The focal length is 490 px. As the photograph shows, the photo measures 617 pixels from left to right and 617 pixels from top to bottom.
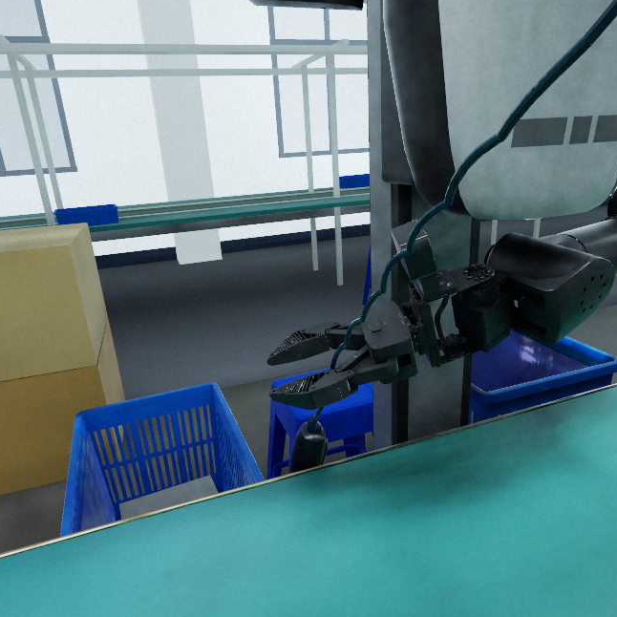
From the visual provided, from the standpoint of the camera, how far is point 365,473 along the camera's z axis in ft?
2.005

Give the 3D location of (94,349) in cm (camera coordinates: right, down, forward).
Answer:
(-74.3, 14.3, 170.2)

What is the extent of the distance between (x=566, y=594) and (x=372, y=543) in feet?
0.595

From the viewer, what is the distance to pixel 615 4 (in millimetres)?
197

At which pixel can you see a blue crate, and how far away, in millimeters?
(90, 506), 1182 millimeters

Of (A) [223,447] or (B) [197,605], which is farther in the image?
(A) [223,447]

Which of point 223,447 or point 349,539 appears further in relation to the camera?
point 223,447

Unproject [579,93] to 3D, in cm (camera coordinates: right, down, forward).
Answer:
(24.6, -19.5, 44.6)

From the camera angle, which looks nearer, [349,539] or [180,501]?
[349,539]

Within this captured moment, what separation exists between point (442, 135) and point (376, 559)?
1.395ft

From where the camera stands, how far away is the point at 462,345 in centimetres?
57.7

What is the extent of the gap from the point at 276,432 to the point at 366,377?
1014mm

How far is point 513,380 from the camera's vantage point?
1.547 meters

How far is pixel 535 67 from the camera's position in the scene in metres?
0.429

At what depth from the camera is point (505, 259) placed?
1.873 feet

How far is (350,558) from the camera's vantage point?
48.5 cm

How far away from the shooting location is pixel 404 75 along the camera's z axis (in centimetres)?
49.6

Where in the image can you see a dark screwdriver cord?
(506, 127)

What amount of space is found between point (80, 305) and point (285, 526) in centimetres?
133.3

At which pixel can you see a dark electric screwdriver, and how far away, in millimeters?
(304, 452), 616 millimeters
